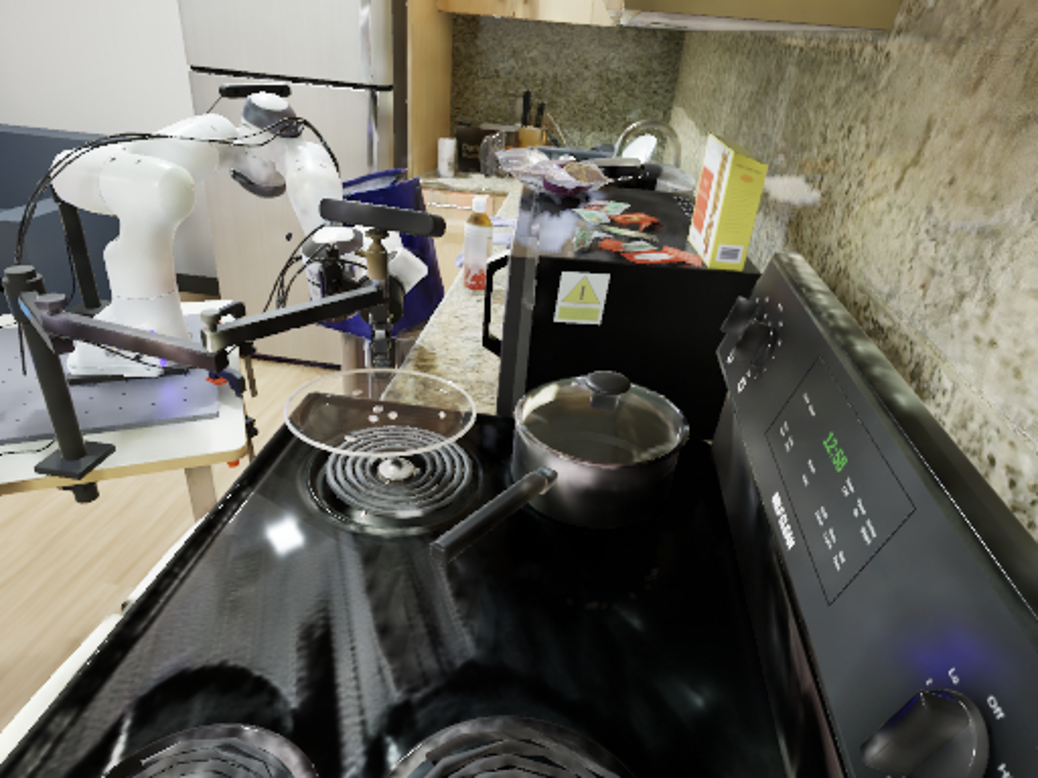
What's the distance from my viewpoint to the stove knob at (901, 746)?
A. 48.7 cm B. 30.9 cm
B.
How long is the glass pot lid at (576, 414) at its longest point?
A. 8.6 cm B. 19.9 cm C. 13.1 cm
B.
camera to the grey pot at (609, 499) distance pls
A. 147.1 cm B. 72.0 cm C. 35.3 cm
B.
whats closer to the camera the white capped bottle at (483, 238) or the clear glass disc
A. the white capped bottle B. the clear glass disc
B.
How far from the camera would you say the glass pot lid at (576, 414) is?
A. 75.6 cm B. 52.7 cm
A.
